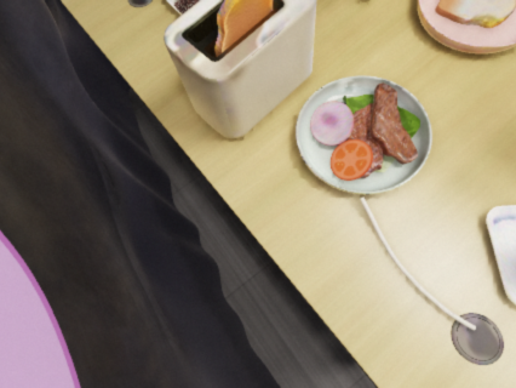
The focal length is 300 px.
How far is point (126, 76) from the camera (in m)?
0.61
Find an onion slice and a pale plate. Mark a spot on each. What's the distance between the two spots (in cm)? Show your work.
Onion slice: at (337, 118), depth ≈ 50.8 cm
Pale plate: at (315, 158), depth ≈ 50.8 cm
Gap across the image ≈ 7.7 cm
Depth gap = 50.8 − 50.8 = 0.0 cm
Total distance = √(gap across the image² + depth gap²) = √(7.7² + 0.0²) = 7.7 cm
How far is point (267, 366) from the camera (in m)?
1.07
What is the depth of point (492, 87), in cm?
51.5
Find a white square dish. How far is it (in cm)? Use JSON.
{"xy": [515, 229], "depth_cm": 43.9}
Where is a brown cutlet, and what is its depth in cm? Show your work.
Position in the image: (384, 131)
Edges: (375, 88), (400, 163)
Span in pixels = √((400 − 375)² + (163 − 88)²) = 79 px
Real span ≈ 13.3 cm
Depth = focal length × real span ÷ span in pixels = 300 × 13.3 ÷ 79 = 50.5 cm
